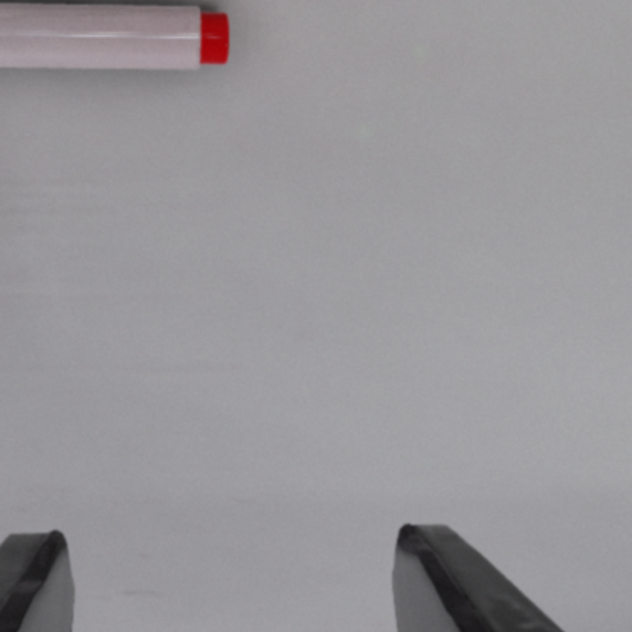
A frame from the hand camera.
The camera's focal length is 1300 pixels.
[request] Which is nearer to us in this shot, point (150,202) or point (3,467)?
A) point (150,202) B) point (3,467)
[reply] A
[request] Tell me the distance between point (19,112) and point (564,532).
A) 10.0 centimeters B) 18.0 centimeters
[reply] B
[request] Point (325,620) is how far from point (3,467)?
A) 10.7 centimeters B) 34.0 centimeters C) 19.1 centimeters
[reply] A
